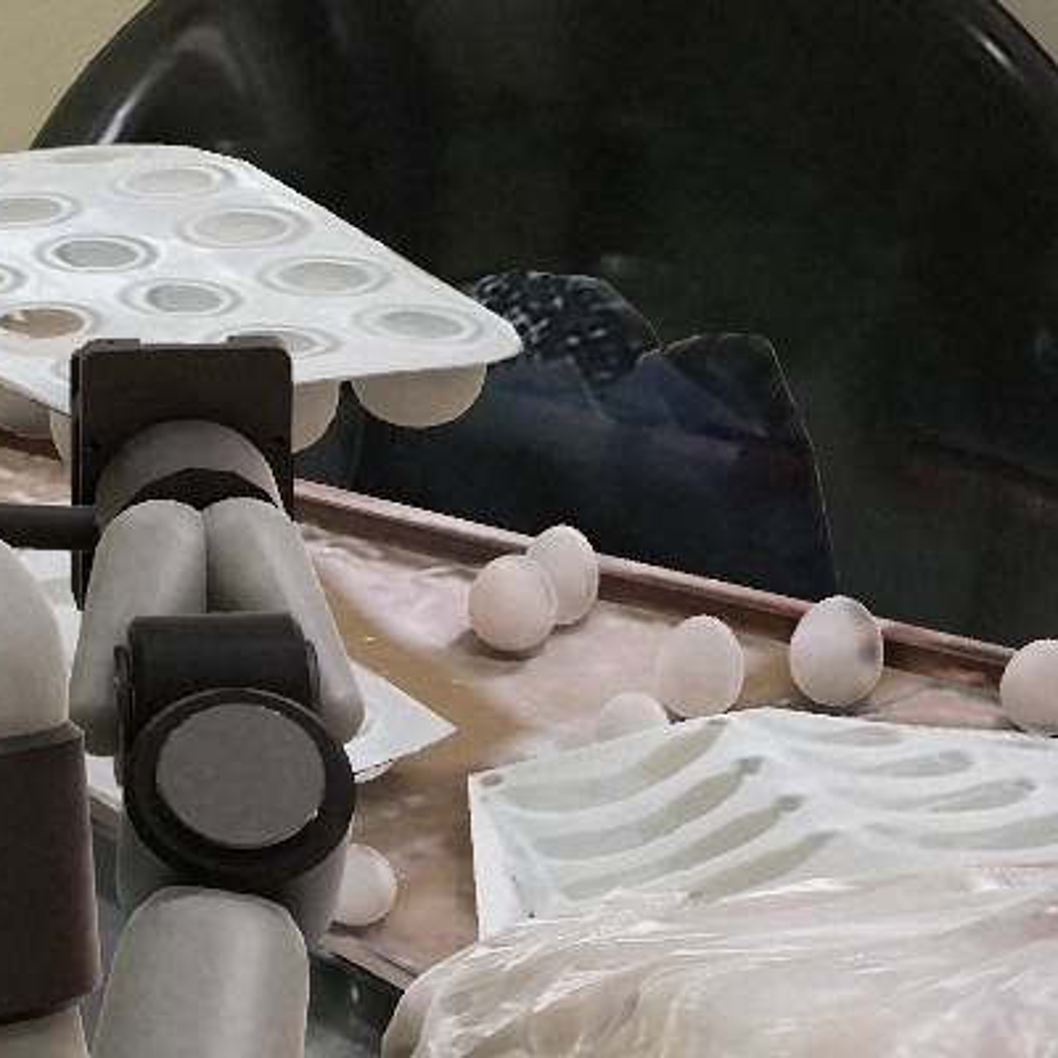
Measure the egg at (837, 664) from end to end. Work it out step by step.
Real size ≈ 4.9 cm
Edges: (837, 597), (837, 706)
Size in pixels = 706 − 597 = 109 px
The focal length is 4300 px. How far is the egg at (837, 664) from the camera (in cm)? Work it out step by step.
Depth = focal length × real size ÷ size in pixels = 4300 × 4.9 ÷ 109 = 193.3 cm
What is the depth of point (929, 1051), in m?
1.320
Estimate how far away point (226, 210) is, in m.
1.563
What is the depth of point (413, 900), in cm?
176.4
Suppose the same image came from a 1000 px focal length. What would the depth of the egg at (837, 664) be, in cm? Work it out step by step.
Depth = focal length × real size ÷ size in pixels = 1000 × 4.9 ÷ 109 = 45.0 cm
